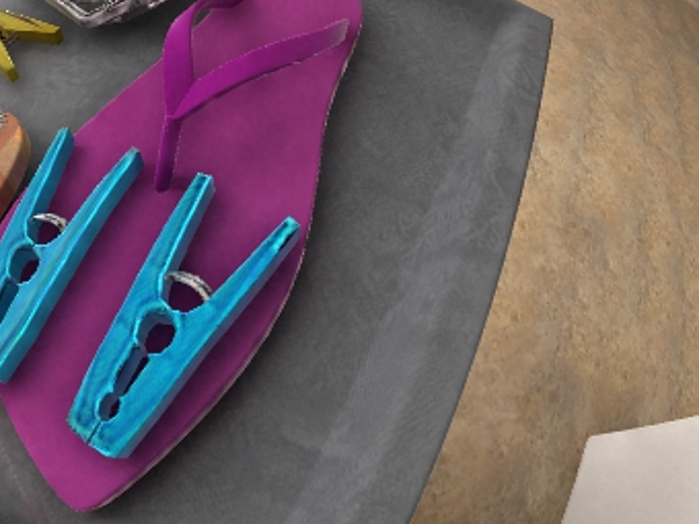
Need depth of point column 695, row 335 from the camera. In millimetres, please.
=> approximately 1377 millimeters
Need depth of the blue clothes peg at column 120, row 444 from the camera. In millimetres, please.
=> approximately 100 millimeters
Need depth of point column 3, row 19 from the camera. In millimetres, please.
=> approximately 166 millimeters
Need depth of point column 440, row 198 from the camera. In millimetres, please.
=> approximately 161 millimeters
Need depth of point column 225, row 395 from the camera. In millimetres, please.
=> approximately 128 millimeters
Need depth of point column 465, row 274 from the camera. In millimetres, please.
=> approximately 133 millimeters
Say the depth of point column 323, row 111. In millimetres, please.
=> approximately 164 millimeters
